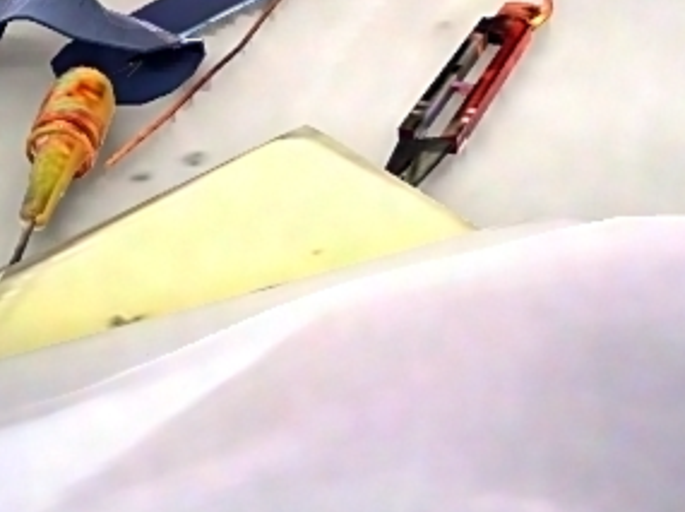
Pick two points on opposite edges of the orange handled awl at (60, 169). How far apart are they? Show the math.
Physical size ≈ 1.5 cm
Edges: (26, 156), (81, 177)
Apparent size = √((81 − 26)² + (177 − 156)²) = 59 px
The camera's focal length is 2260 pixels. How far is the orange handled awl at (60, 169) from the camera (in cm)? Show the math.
Depth = focal length × physical size / apparent size = 2260 × 1.5 / 59 = 57.5 cm
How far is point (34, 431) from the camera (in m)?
0.45
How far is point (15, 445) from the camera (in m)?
0.45
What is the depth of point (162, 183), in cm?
59.9
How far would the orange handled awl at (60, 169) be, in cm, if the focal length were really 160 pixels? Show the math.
Depth = focal length × physical size / apparent size = 160 × 1.5 / 59 = 4.1 cm
